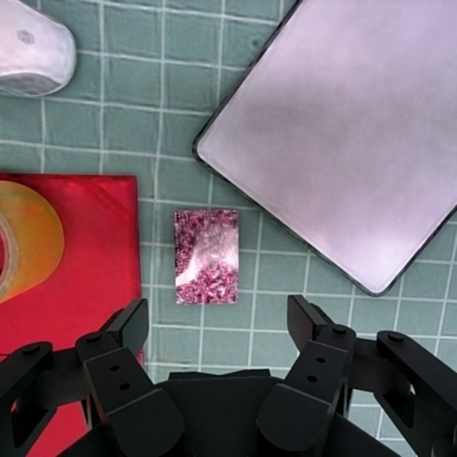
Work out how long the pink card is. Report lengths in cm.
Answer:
8.7 centimeters.
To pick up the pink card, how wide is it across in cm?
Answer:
5.7 centimeters.
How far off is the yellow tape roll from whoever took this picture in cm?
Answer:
18.3 centimeters.
